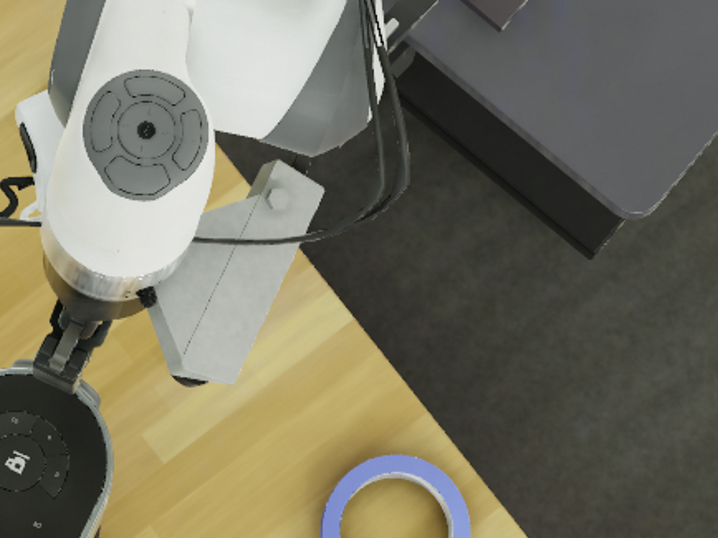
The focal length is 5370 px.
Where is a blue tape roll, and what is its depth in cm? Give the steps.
Pixel: (434, 475)
Edges: (319, 533), (469, 533)
Size in pixels = 469 - 319 = 150 px
Physical size ≈ 10.1 cm
Depth = focal length × physical size / size in pixels = 5370 × 10.1 / 150 = 361.6 cm
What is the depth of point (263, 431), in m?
3.607
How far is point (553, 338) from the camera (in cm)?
433.7
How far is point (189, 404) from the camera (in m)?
3.608
